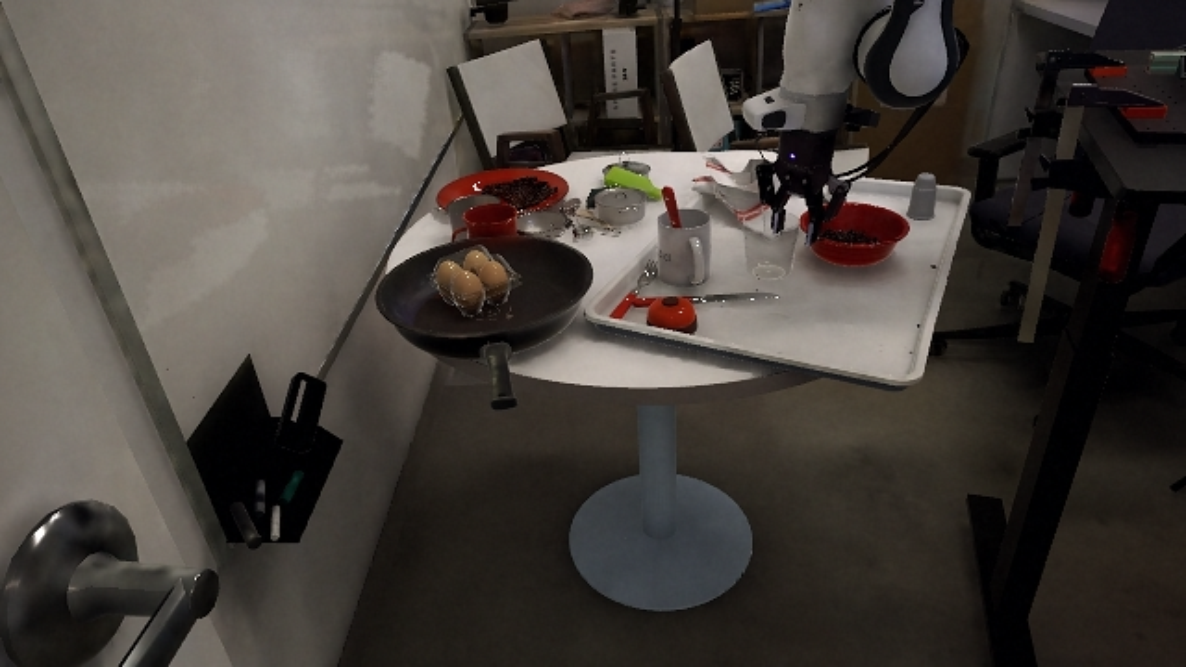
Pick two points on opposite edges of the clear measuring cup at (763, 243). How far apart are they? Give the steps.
Actual size ≈ 7.2 cm
Edge pixels: (745, 240), (794, 248)
Apparent size = √((794 - 745)² + (248 - 240)²) = 50 px
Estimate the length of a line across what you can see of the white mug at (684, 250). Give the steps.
Actual size ≈ 12.6 cm
Edge pixels: (684, 207), (684, 287)
Apparent size = 287 - 207 = 80 px
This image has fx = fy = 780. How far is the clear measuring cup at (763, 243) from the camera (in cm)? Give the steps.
Depth = focal length × actual size / apparent size = 780 × 7.2 / 50 = 112.3 cm
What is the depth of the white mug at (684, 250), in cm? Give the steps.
Depth = focal length × actual size / apparent size = 780 × 12.6 / 80 = 122.8 cm
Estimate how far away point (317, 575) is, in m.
1.315
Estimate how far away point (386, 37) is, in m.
1.861
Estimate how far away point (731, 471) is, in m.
1.900
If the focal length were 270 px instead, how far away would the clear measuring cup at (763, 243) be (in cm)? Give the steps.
Depth = focal length × actual size / apparent size = 270 × 7.2 / 50 = 38.9 cm
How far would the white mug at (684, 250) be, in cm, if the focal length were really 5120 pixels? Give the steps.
Depth = focal length × actual size / apparent size = 5120 × 12.6 / 80 = 806.4 cm
